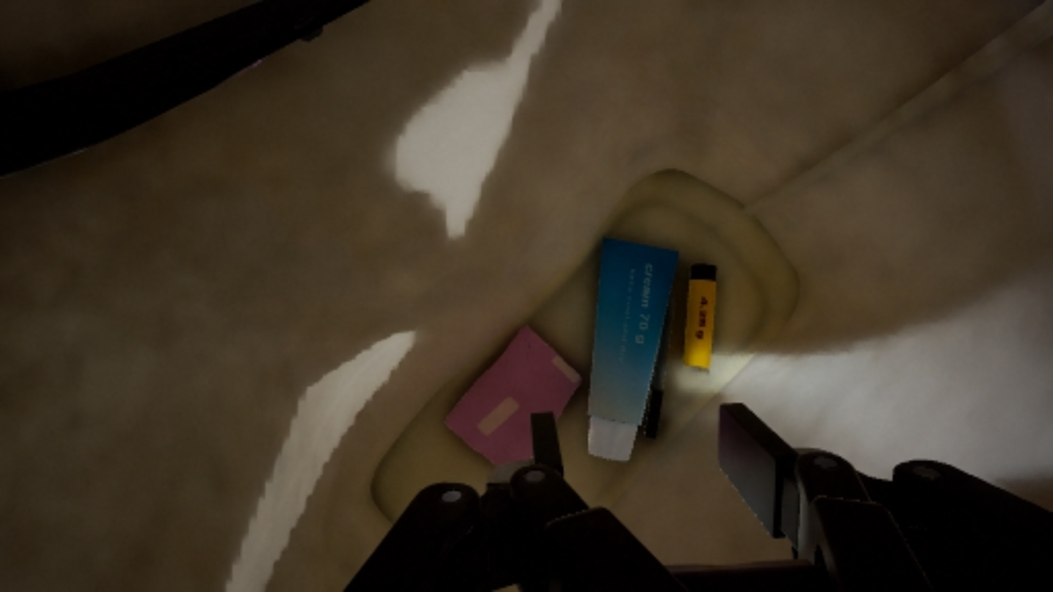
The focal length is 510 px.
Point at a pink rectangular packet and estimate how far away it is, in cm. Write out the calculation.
Location: (498, 408)
Endpoints: (477, 450), (558, 355)
Span in pixels = √((558 - 477)² + (450 - 355)²) = 125 px
Actual span ≈ 7.8 cm
Distance from the camera = focal length × actual span / span in pixels = 510 × 7.8 / 125 = 31.8 cm
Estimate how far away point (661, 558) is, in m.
0.26
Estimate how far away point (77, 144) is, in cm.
6.8
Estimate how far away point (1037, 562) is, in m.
0.09
